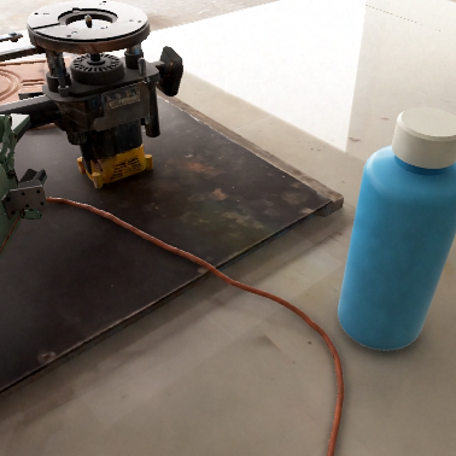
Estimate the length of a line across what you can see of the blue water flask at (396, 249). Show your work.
Actual size ≈ 10.7 cm
Endpoints: (351, 240), (446, 260)
Apparent size = √((446 − 351)² + (260 − 240)²) = 97 px
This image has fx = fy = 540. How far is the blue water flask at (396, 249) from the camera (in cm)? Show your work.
Distance from the camera = focal length × actual size / apparent size = 540 × 10.7 / 97 = 59.6 cm
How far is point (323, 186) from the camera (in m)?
0.903
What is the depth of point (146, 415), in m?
0.594
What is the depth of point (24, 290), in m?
0.685
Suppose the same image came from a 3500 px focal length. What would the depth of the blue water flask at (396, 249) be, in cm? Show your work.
Distance from the camera = focal length × actual size / apparent size = 3500 × 10.7 / 97 = 386.1 cm
